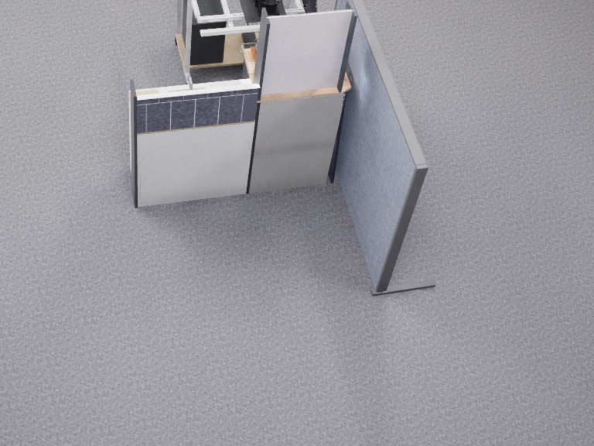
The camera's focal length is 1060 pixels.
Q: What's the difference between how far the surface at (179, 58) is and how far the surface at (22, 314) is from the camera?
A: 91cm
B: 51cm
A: A
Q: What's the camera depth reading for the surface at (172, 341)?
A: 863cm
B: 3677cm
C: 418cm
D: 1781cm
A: C
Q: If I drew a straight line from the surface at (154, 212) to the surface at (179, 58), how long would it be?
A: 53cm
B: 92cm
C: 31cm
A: B
